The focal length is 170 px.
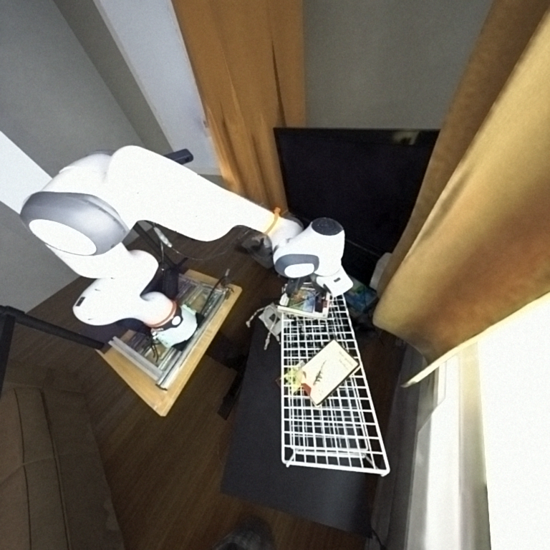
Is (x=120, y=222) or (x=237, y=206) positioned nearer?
(x=120, y=222)

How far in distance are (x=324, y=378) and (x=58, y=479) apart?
154.6 cm

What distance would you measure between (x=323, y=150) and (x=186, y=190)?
95.5 cm

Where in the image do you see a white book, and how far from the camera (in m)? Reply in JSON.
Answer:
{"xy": [338, 359], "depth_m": 0.542}

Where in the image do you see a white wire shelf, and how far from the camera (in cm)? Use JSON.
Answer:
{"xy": [382, 472], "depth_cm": 38.8}

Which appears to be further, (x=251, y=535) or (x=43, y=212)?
(x=251, y=535)

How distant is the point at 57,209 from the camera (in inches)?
8.99

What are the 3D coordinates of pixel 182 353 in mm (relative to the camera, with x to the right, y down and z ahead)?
(-398, 339, 744)

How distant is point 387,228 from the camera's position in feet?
2.98

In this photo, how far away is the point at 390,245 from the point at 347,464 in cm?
100.6

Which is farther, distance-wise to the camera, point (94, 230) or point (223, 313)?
point (223, 313)

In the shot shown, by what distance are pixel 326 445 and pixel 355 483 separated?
12.8 cm

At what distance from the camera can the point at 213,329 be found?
825mm

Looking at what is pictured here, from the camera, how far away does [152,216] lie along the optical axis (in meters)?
0.29

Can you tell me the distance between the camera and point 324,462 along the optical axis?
67.0cm

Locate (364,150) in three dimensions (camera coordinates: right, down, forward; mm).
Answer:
(403, -562, 779)

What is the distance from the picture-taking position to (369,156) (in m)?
0.77

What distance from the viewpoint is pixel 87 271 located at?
0.39 metres

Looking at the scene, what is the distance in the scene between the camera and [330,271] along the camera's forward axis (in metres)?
0.45
